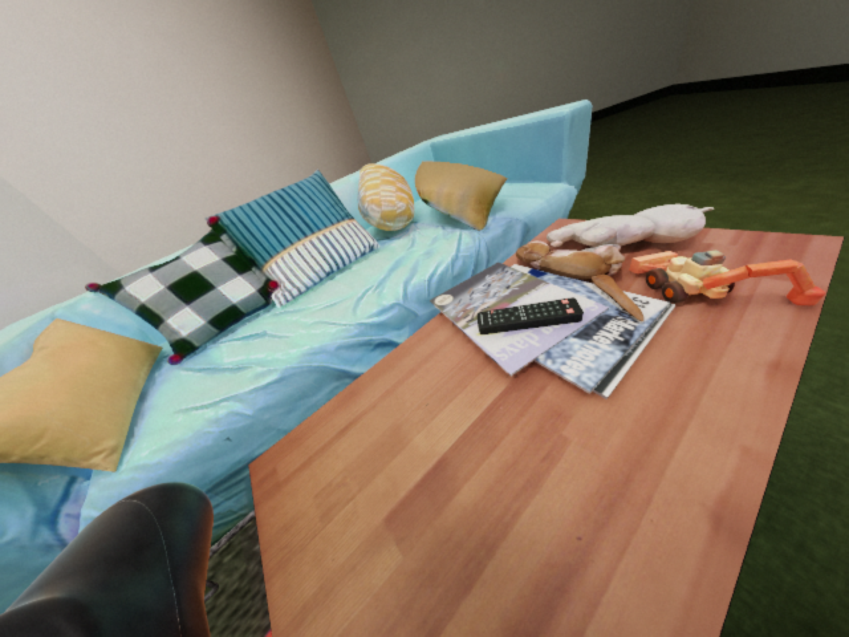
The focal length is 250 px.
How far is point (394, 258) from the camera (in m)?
0.892
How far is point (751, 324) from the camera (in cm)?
32.7
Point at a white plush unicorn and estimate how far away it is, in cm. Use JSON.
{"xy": [604, 232], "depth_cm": 47.2}
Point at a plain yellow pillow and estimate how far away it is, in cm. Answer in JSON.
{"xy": [55, 392], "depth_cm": 51.4}
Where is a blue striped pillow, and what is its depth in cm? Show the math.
Location: (312, 244)
Edge pixels: (244, 262), (342, 202)
Size in pixels = sqrt((342 - 244)^2 + (262 - 202)^2) = 115 px
True size ≈ 42.7 cm
Distance = focal length * true size / size in pixels = 250 * 42.7 / 115 = 92.8 cm
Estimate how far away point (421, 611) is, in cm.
22.3
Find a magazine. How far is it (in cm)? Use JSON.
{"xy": [583, 357], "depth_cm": 34.8}
